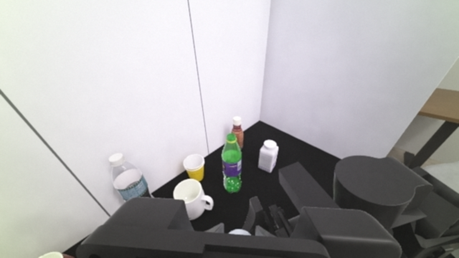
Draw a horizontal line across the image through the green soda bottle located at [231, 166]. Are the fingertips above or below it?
below
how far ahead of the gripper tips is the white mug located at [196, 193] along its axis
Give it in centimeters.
32.4
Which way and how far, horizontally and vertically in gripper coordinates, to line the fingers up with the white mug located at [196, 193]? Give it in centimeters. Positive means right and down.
[-14.9, 24.6]
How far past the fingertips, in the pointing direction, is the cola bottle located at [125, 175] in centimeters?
19.9
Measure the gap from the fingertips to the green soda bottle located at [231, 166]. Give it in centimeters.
32.4
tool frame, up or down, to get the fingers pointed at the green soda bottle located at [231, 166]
down
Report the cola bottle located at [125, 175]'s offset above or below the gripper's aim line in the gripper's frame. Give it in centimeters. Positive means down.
9.6
